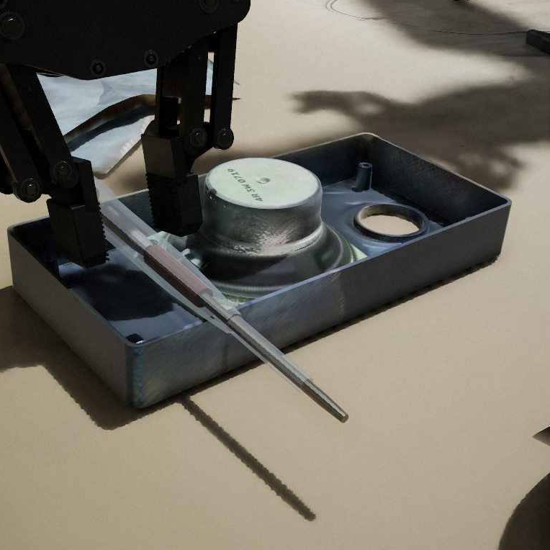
Question: Straight-line distance, the clear handled screwdriver @ (198, 296) to the speaker housing @ (469, 222)? In centimetres, please. Number only.
Answer: 11.2

Question: Is the distance from the camera to the speaker housing @ (469, 222) smaller than the distance from the camera to the clear handled screwdriver @ (198, 296)? Return a boolean.
Answer: false

Question: Tell me the distance between the spot at pixel (319, 522) and the spot at pixel (407, 417). In centimetres, please. Number only.
Answer: 4.8

